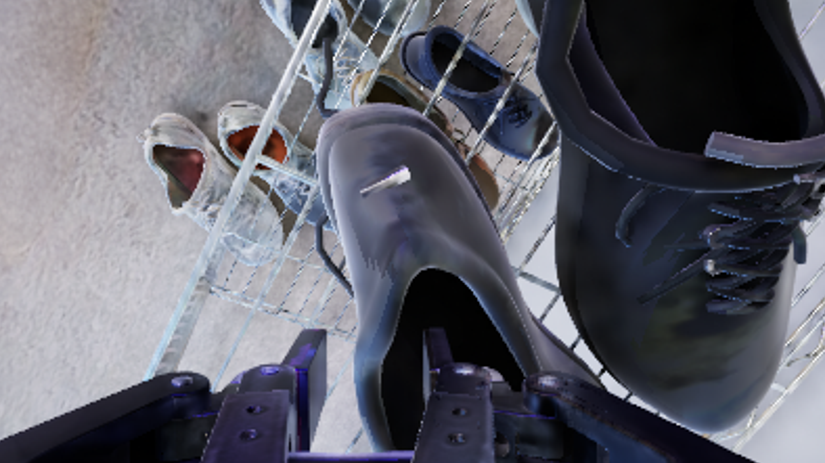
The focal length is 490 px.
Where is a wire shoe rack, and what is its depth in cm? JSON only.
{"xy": [208, 277], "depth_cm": 71.0}
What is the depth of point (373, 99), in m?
0.62
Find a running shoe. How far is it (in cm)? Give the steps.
Location: (179, 158)
Edge pixels: (165, 190), (213, 147)
Size in the image = √((213 - 165)² + (190 - 147)²) = 64 px
Real size ≈ 9.7 cm
Depth = focal length · real size / size in the image = 490 · 9.7 / 64 = 74.3 cm
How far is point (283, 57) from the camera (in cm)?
75.5
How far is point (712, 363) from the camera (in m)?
0.22
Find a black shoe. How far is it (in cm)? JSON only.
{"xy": [717, 49], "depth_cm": 19.9}
